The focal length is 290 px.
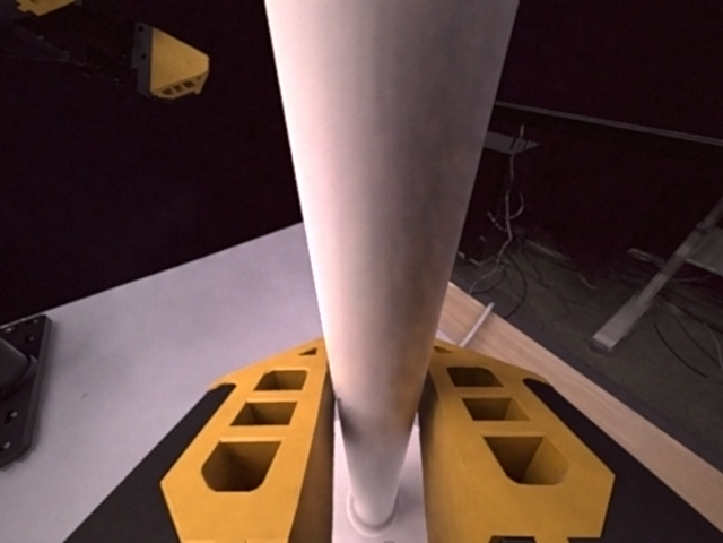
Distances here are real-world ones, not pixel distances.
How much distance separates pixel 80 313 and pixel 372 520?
1.550ft

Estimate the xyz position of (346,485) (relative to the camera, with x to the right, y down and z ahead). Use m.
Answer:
(-0.009, 0.124, 0.169)

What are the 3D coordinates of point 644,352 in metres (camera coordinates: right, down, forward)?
(1.028, 0.293, 1.061)

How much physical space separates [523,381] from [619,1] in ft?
4.70

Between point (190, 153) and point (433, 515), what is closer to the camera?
point (433, 515)

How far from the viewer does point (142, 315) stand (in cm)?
39.7

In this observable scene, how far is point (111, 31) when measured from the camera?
0.872 feet

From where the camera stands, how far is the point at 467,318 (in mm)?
403

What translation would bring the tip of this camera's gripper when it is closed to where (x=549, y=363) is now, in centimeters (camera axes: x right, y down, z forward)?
(21.9, 8.5, 25.1)

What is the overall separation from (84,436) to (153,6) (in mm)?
916

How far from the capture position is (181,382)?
31.9cm

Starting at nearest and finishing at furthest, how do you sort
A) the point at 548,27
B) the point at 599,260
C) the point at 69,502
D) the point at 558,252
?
the point at 69,502, the point at 548,27, the point at 599,260, the point at 558,252

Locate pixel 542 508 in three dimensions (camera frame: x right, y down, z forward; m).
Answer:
(0.023, 0.030, 0.036)

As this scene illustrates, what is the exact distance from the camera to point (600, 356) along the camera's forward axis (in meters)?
1.05

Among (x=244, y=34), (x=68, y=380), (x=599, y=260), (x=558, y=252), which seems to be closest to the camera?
(x=68, y=380)

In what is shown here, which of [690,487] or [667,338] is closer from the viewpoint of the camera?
[690,487]

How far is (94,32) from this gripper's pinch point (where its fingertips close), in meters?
0.36

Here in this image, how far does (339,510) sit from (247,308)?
293 mm

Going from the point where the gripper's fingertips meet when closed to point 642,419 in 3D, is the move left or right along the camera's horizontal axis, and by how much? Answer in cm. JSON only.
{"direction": "right", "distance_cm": 28.1}

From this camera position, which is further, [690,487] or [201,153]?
[201,153]

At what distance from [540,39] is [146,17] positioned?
1.30 meters

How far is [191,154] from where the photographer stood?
0.90 meters

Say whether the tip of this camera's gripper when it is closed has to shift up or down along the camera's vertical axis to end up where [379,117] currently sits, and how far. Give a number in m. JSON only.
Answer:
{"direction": "up", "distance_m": 0.036}

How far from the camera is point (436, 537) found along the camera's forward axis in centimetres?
6.2

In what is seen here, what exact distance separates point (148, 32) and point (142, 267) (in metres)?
0.91

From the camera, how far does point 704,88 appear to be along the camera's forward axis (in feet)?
2.78

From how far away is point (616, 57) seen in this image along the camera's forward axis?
96.1 centimetres
